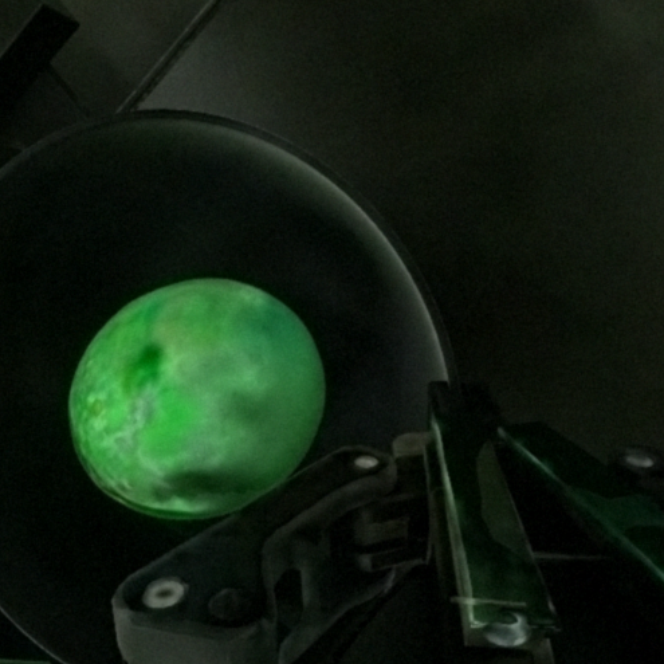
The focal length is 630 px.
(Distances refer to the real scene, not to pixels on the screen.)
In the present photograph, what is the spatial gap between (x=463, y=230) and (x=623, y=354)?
7.9 centimetres

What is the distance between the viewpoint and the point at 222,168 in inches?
7.99

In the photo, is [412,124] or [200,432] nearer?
[200,432]

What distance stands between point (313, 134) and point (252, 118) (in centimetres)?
2.8

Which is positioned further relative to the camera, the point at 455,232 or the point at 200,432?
the point at 455,232

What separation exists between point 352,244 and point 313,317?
0.117 feet

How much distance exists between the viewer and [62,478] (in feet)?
0.755

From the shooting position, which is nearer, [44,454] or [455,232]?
[44,454]

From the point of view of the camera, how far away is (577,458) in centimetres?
10.6

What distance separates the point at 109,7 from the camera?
3.425 ft

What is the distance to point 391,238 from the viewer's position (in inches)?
6.27

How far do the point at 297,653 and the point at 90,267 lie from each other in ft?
0.539

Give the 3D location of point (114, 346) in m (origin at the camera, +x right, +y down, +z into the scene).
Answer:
(-0.061, 0.004, 0.176)

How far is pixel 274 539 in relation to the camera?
0.100 metres

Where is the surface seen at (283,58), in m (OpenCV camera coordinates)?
(-0.020, -0.114, 0.261)

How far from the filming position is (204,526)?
0.786ft

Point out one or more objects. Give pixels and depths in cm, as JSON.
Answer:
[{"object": "green ball", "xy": [161, 415], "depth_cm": 16.4}]

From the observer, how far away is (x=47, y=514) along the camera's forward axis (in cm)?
22.2
